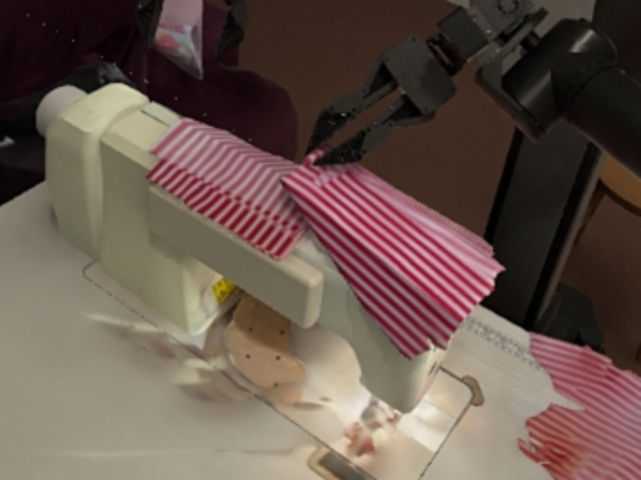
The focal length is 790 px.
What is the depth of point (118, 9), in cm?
170.5
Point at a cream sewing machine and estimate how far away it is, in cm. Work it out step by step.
Pixel: (356, 381)
Edges: (49, 124), (433, 456)
Span in the image = √((433 - 49)² + (456 - 124)²) = 508 px
True span ≈ 60.9 cm
Depth = focal length · true span / span in the image = 790 · 60.9 / 508 = 94.7 cm
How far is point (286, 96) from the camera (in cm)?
207.5
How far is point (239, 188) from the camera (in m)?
0.887
